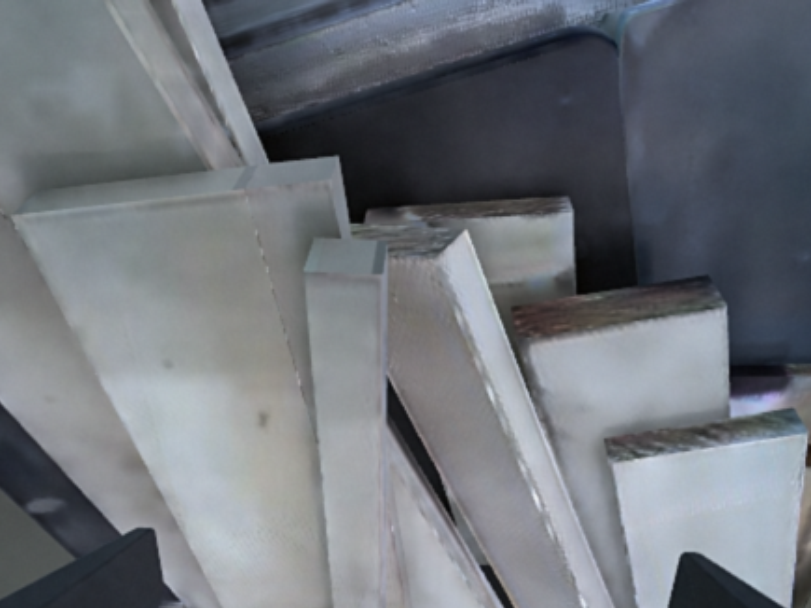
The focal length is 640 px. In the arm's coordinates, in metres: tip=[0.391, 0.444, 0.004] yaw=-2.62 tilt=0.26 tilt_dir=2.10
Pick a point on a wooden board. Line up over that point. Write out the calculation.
Wooden board: at (137, 275)
Spot straight below the gripper: (425, 280)
Gap right in the image ≈ -0.078 m
Gap up in the image ≈ 0.008 m
Image right, in the arm's axes = (cos(yaw), sin(yaw)) = (cos(-2.62), sin(-2.62)) = (-0.867, -0.498)
Image up, in the arm's axes = (-sin(yaw), cos(yaw)) = (0.498, -0.867)
Move = gap right × image right + gap up × image up = -0.078 × (-0.867, -0.498) + 0.008 × (0.498, -0.867) = (0.072, 0.032) m
New position = tip + move = (0.391, 0.444) + (0.072, 0.032) = (0.463, 0.476) m
Distance to move = √(0.072² + 0.032²) = 0.079 m
Lined up already (within 0.02 m)? 0.079 ≥ 0.02, so no
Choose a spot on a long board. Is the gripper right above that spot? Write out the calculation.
Long board: at (198, 32)
Spot straight below the gripper: (425, 280)
Gap right in the image ≈ -0.063 m
Gap up in the image ≈ 0.058 m
Image right, in the arm's axes = (cos(yaw), sin(yaw)) = (cos(-2.62), sin(-2.62)) = (-0.867, -0.498)
Image up, in the arm's axes = (-sin(yaw), cos(yaw)) = (0.498, -0.867)
Move = gap right × image right + gap up × image up = -0.063 × (-0.867, -0.498) + 0.058 × (0.498, -0.867) = (0.084, -0.019) m
New position = tip + move = (0.391, 0.444) + (0.084, -0.019) = (0.475, 0.425) m
Distance to move = √(0.084² + (-0.019)²) = 0.086 m
Lined up (within 0.02 m)? 0.086 ≥ 0.02, so no
